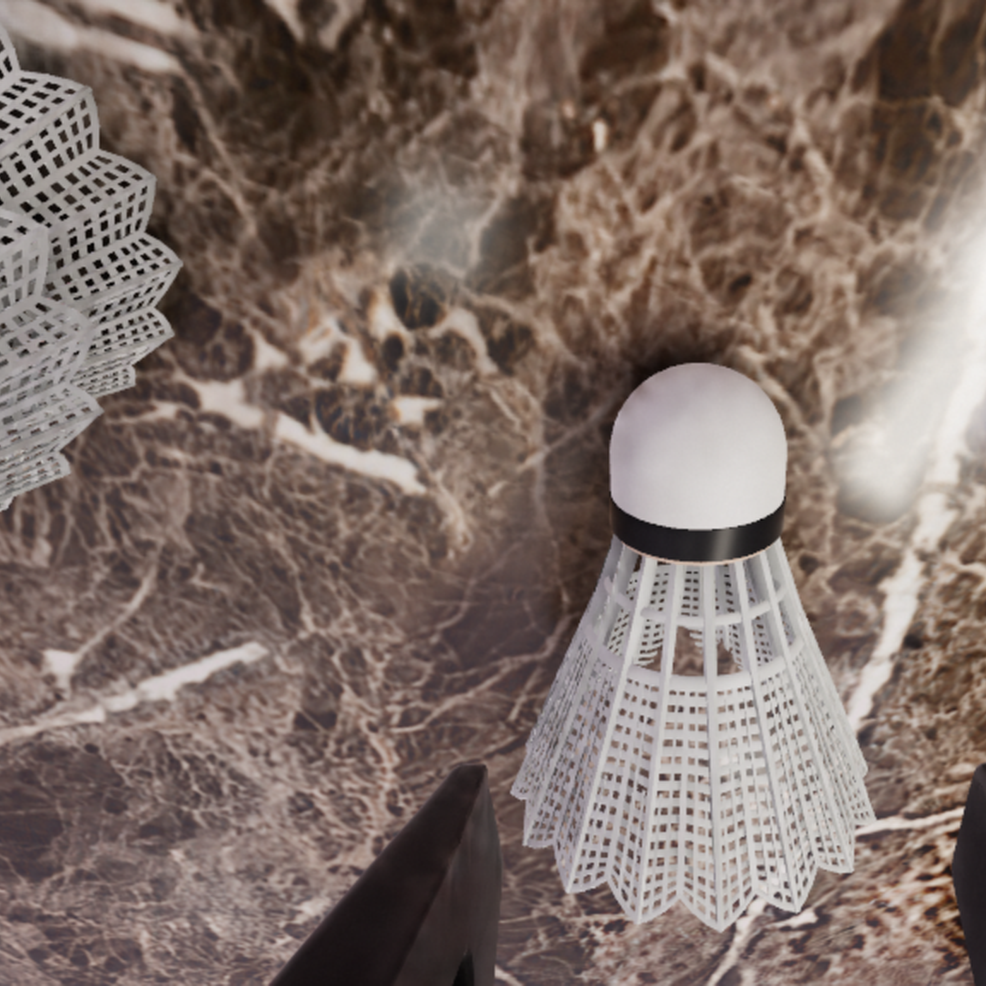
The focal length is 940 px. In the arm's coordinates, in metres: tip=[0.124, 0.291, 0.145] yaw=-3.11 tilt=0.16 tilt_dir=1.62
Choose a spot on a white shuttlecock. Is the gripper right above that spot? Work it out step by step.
White shuttlecock: at (714, 459)
Where the gripper would land: (695, 465)
Offset right in the image: about 0.002 m
Offset up in the image: about 0.001 m
Image right, in the arm's axes = (cos(yaw), sin(yaw)) = (cos(-3.11), sin(-3.11)) = (-1.000, -0.032)
Image up, in the arm's axes = (-sin(yaw), cos(yaw)) = (0.032, -1.000)
Move = offset right * image right + offset up * image up = 0.002 * (-1.000, -0.032) + 0.001 * (0.032, -1.000) = (-0.002, -0.001) m
Goal = tip + move = (0.124, 0.291) + (-0.002, -0.001) = (0.122, 0.290) m
Distance to move = sqrt((-0.002)^2 + (-0.001)^2) = 0.002 m
Lined up (within 0.02 m)? 0.002 < 0.02, so yes
